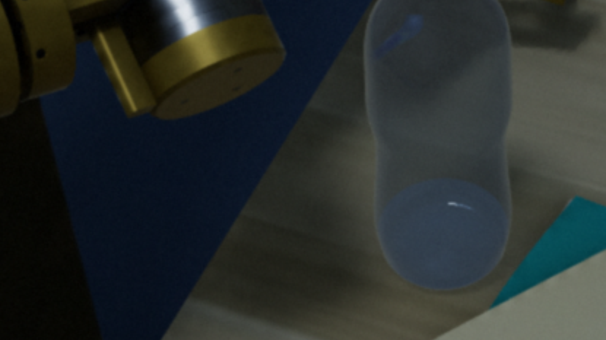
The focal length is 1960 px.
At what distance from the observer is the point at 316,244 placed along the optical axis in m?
1.02

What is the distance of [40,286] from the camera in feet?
4.41

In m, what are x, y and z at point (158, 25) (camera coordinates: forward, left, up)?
(0.798, 0.059, 0.059)

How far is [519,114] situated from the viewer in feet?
3.51

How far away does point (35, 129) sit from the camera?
4.178 ft

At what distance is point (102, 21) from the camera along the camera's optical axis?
808mm

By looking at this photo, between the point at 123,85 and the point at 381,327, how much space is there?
0.792ft

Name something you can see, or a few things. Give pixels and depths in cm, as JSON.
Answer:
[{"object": "clear water bottle", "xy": [413, 95], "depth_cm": 87.8}]

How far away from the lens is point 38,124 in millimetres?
1276

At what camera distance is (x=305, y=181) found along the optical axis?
1049mm

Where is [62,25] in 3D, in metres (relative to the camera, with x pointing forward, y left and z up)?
(0.777, 0.095, 0.057)

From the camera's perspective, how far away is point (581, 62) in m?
1.09
